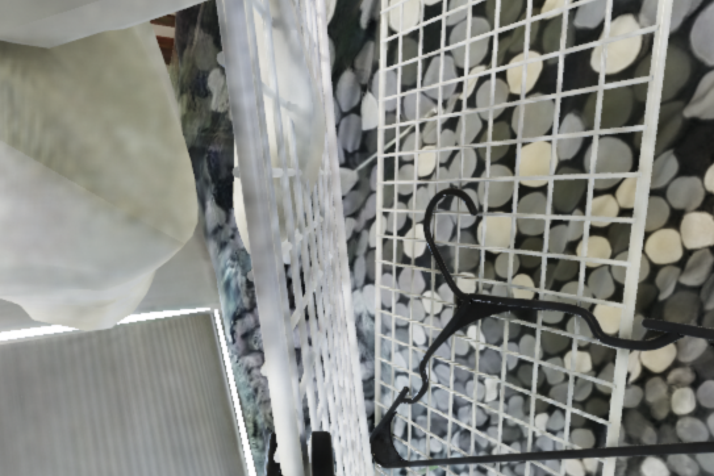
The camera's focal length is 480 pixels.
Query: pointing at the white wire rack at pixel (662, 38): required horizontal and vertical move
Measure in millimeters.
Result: 203 millimetres right, then 156 millimetres up
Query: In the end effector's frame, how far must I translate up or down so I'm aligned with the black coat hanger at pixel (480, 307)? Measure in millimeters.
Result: 29 millimetres down
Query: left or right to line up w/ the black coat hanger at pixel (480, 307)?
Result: right
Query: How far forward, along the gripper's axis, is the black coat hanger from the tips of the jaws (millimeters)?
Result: 232 millimetres
